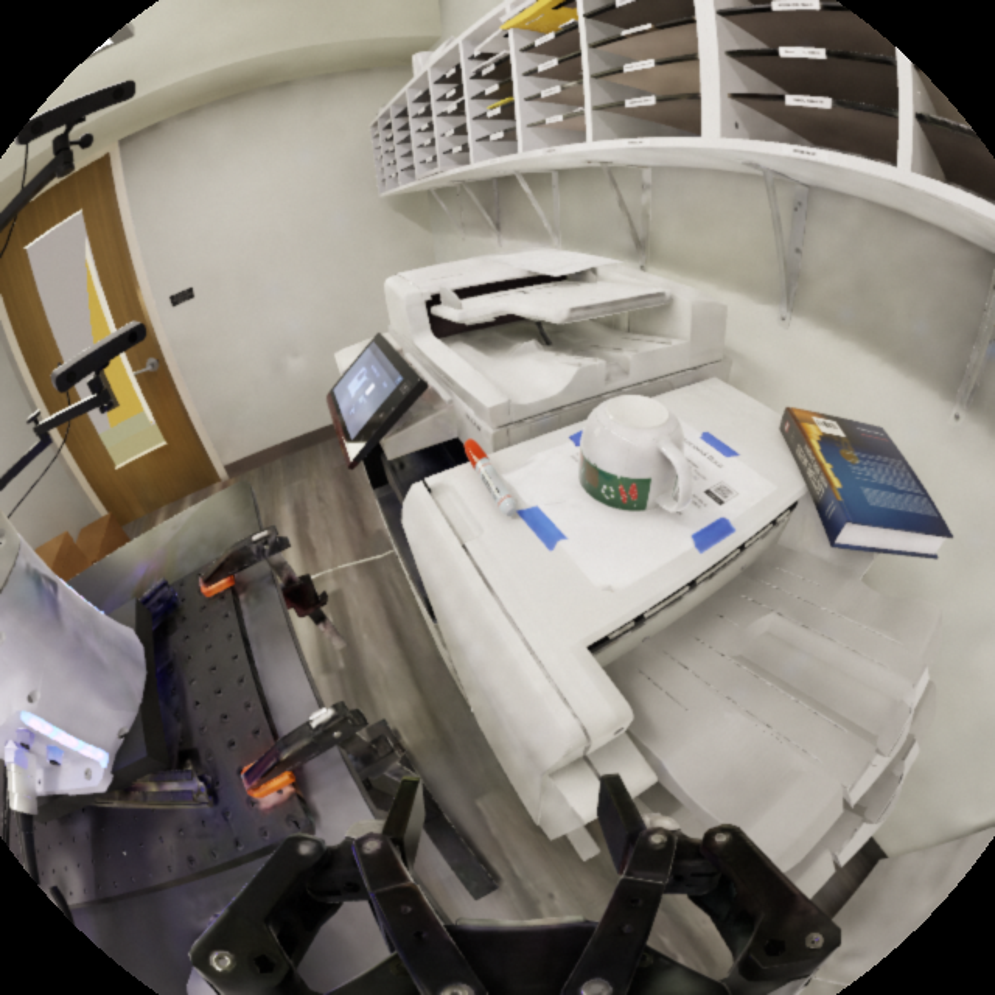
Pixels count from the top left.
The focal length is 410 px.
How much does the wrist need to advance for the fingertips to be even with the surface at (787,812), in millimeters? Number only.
56

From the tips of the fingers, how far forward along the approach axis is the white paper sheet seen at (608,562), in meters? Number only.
0.24

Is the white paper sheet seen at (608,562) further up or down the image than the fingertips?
up

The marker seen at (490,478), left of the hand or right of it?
left

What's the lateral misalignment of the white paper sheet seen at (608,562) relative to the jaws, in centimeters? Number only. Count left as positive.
-10

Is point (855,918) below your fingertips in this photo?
yes

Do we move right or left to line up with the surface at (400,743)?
left

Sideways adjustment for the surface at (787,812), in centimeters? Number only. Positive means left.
-20

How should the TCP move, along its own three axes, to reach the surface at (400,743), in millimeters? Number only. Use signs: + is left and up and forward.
(91, -95, 186)

